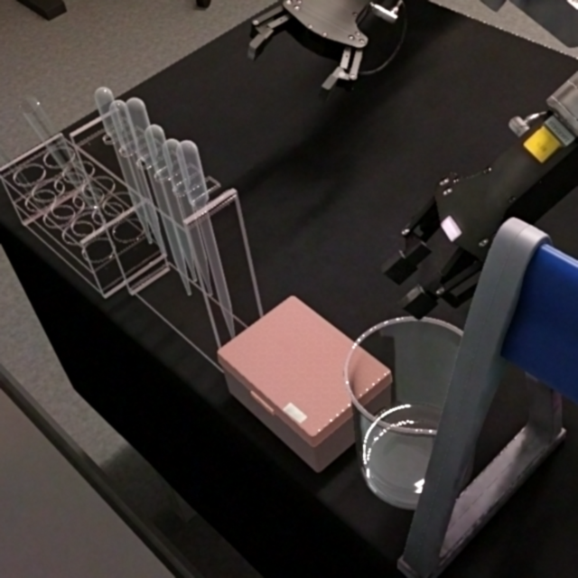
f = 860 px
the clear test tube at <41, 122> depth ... 73.7 centimeters
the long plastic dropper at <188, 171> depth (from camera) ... 58.2 centimeters
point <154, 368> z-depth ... 77.9 centimeters
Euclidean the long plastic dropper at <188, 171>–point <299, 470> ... 24.8 centimeters
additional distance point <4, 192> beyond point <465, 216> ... 38.9 centimeters
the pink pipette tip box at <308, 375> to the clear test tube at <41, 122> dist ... 32.0 centimeters
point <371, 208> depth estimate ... 85.3 centimeters
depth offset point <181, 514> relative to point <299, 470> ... 77.7 centimeters
